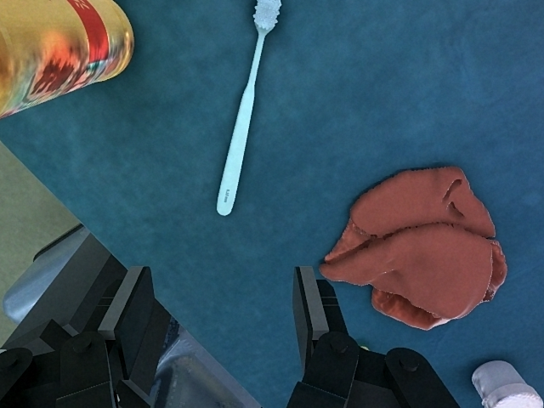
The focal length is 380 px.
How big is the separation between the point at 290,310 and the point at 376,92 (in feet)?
0.774

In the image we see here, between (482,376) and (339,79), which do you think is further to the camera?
(482,376)

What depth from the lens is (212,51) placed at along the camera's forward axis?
0.952 ft

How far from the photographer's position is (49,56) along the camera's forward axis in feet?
0.522

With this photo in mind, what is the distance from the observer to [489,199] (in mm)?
358

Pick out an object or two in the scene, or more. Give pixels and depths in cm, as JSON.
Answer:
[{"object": "small white jar", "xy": [496, 376], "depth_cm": 43.1}, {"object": "toothbrush", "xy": [223, 208], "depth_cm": 34.2}, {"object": "reddish-brown cloth", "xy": [388, 226], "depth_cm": 34.7}]

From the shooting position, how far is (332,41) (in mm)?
292

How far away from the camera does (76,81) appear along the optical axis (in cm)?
20.0

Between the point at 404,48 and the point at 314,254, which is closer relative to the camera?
the point at 404,48

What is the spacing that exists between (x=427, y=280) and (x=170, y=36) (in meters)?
0.305

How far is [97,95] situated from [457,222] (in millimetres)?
331

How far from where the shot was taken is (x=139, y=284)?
135mm

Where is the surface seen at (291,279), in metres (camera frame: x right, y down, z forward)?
(0.019, 0.077, 0.388)

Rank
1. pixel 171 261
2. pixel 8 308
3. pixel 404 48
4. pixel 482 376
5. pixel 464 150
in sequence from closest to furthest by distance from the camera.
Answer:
pixel 404 48 → pixel 464 150 → pixel 171 261 → pixel 482 376 → pixel 8 308

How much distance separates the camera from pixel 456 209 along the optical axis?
35.2cm

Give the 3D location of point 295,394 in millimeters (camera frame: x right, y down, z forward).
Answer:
(5, 45, 90)

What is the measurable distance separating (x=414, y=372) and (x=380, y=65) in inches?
10.07

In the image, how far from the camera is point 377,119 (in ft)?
1.051
